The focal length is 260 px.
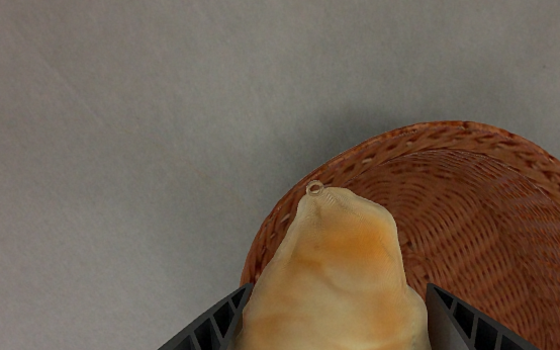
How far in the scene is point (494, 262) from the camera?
0.598 ft

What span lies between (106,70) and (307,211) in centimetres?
21.9

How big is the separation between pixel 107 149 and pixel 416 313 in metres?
0.242

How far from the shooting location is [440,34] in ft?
0.581

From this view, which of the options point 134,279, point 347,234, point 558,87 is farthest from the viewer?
point 134,279

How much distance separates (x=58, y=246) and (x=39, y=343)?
0.320 ft

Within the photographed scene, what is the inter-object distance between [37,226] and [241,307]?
23.8 centimetres

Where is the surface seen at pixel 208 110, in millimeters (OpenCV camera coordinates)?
(-51, -49, 212)

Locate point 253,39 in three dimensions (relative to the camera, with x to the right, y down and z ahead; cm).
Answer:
(-1.6, -9.9, 20.0)

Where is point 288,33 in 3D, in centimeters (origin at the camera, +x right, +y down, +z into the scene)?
(1.0, -10.3, 19.5)

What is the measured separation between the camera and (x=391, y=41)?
0.602 ft

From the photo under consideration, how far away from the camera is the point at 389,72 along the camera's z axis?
0.186 m

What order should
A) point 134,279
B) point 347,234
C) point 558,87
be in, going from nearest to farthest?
point 347,234 → point 558,87 → point 134,279

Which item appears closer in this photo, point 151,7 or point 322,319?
point 322,319

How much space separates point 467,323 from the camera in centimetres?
7.8

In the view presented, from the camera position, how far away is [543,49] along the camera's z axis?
0.165 metres

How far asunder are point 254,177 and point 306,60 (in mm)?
99

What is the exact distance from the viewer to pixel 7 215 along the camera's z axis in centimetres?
24.9

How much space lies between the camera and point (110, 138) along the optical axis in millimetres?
227

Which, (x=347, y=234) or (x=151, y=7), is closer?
(x=347, y=234)

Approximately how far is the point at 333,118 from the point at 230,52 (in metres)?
0.090

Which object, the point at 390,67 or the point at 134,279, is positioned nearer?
the point at 390,67

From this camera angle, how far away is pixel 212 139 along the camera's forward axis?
21.4 cm
